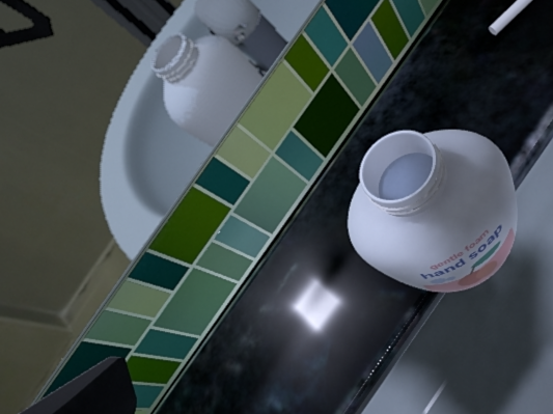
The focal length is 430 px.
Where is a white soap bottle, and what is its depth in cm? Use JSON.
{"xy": [449, 197], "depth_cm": 18.4}
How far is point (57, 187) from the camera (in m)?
0.207
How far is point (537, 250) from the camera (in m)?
0.304
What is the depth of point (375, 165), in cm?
19.9
